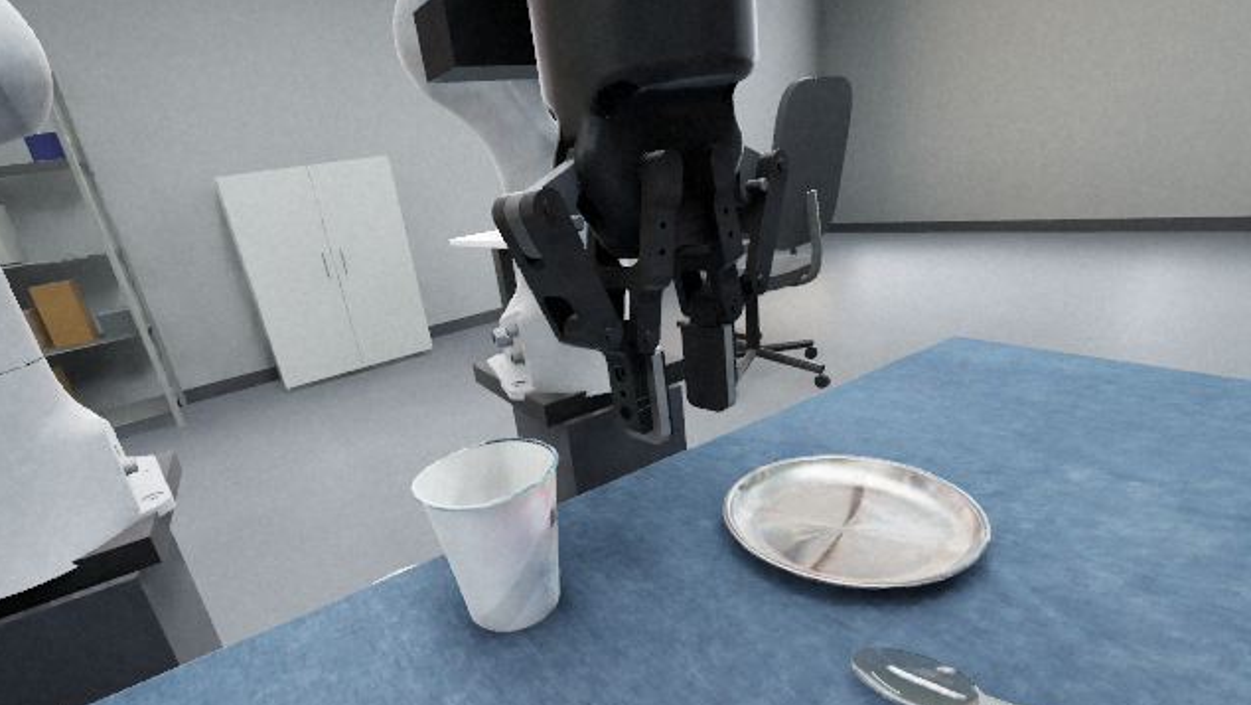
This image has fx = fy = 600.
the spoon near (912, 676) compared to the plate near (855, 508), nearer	spoon
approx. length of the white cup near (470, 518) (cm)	10.2
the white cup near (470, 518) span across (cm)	6.3
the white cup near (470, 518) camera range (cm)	28.5
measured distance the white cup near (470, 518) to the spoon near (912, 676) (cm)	20.4
